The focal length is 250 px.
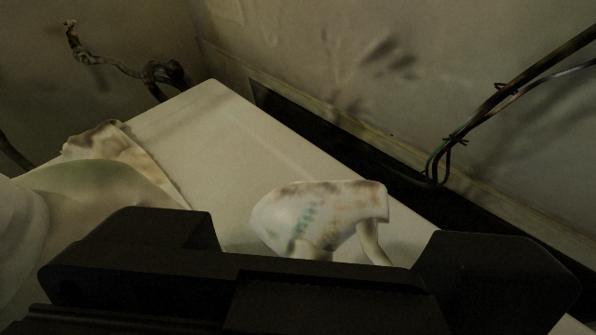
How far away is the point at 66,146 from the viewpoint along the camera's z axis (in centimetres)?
35.4

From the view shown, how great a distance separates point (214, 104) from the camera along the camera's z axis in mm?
425

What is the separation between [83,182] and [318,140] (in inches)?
17.22

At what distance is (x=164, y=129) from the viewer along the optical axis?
0.399 metres

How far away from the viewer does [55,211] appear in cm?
9.6

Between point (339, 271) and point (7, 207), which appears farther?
point (7, 207)

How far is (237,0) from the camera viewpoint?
1.534 feet

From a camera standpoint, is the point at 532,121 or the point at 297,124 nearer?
the point at 532,121

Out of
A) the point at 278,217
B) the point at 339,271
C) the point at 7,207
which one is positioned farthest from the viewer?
the point at 278,217

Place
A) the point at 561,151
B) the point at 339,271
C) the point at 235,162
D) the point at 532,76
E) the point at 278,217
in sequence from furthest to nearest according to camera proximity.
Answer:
the point at 235,162, the point at 561,151, the point at 532,76, the point at 278,217, the point at 339,271

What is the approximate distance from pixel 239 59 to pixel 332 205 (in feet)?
1.801

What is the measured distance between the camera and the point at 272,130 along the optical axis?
36.1cm

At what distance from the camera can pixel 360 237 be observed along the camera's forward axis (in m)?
0.133

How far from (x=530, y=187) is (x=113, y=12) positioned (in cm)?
80.7

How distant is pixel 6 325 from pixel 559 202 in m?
0.399

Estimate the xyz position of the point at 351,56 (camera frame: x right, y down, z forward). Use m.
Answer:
(0.074, -0.153, 0.345)

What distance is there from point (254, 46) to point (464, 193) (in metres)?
0.456

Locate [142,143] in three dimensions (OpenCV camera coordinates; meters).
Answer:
(-0.237, -0.036, 0.383)

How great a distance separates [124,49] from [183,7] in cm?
18.4

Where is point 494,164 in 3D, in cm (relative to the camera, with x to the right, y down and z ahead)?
(22.3, -0.4, 28.3)

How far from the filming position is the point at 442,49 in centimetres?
25.5

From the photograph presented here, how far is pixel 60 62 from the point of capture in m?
0.538

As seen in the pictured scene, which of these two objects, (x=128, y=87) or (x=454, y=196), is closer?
(x=454, y=196)
